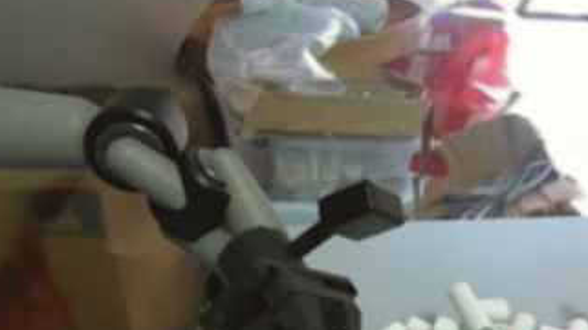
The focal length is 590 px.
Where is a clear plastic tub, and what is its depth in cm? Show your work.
Position in the image: (315, 151)
Opposite edges: (234, 134), (422, 134)
Size in the image = 422 − 234 = 188 px
Actual size ≈ 40.4 cm
Distance = focal length × actual size ÷ size in the image = 590 × 40.4 ÷ 188 = 126.8 cm
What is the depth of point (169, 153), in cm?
41.3
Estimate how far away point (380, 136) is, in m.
1.277
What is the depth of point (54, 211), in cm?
99.1
